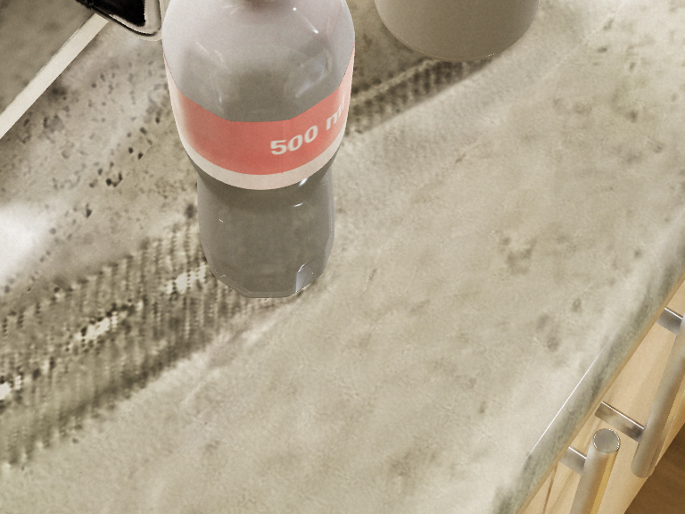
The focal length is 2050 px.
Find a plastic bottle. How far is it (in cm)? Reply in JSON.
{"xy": [225, 67], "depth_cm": 61.9}
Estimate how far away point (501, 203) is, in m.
0.78
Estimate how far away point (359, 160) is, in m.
0.79
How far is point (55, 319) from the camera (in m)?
0.76
